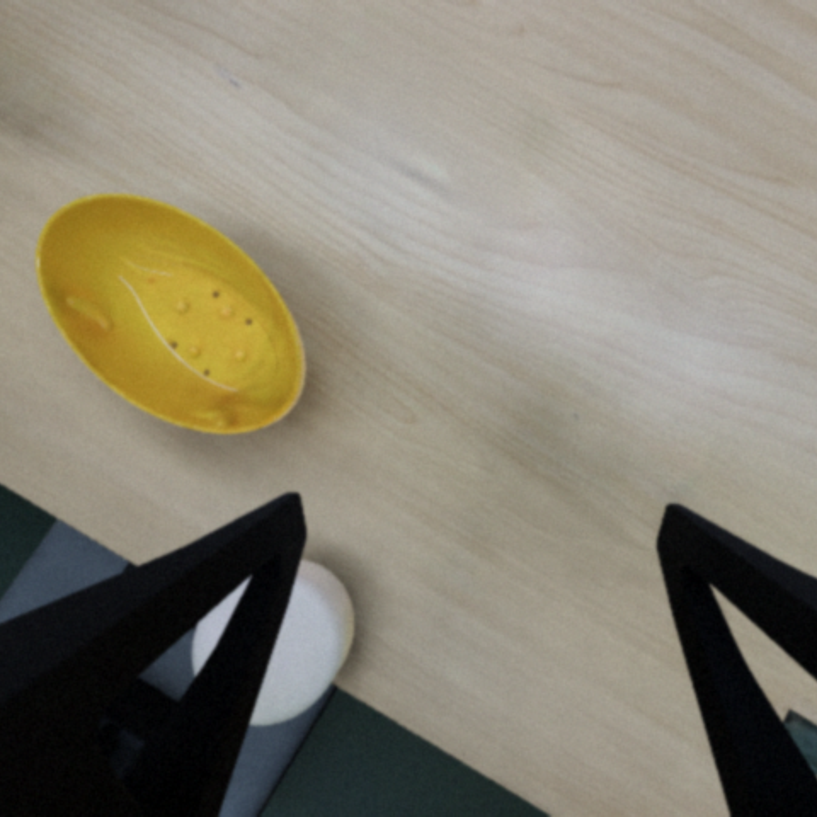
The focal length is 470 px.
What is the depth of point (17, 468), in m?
0.238
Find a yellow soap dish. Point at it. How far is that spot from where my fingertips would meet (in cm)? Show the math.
Where the fingertips would meet: at (483, 518), depth ≈ 11.7 cm
Yellow soap dish: at (223, 341), depth ≈ 22.6 cm
Ahead = object depth - fingertip depth = 22.6 - 11.7 = 10.9 cm
Right of the fingertips ≈ -12.5 cm
Down from the fingertips ≈ -6.0 cm
Straight-line distance = sqrt(ahead^2 + right^2 + down^2) = sqrt(10.9^2 + (-12.5)^2 + (-6.0)^2) = 17.6 cm
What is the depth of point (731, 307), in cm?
26.1
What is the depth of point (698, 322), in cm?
25.9
